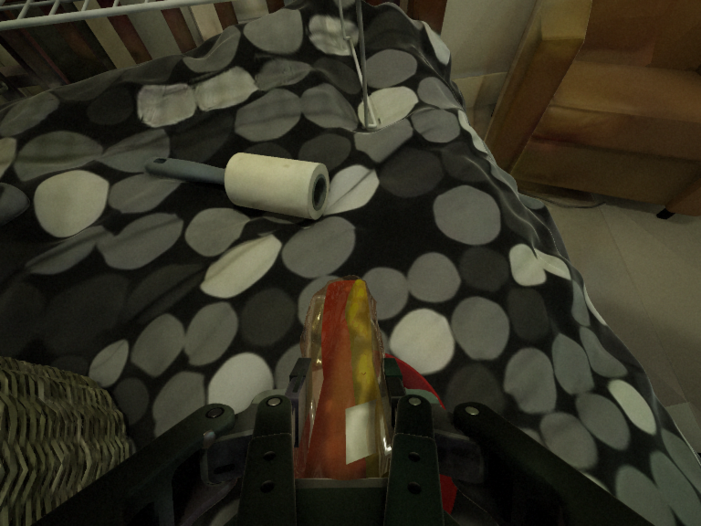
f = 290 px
(1) Give me the range from the camera to the white lint roller located at column 240, row 181.
Solution: Estimated at 31.0 cm.
(2) Distance from camera: which is greater, pixel column 23, row 29 or pixel column 651, row 223?
Solution: It's pixel column 651, row 223.
(3) Which of pixel column 538, row 187 and pixel column 673, row 413 is at the front, depth-wise?
Solution: Looks like pixel column 673, row 413.
(4) Which is nearer to the camera, would you say: pixel column 529, row 115 or pixel column 614, row 379?
Solution: Should be pixel column 614, row 379.
(5) How far into the scene is pixel column 441, row 290, counting from the camera?
Solution: Somewhere near 25.8 cm.
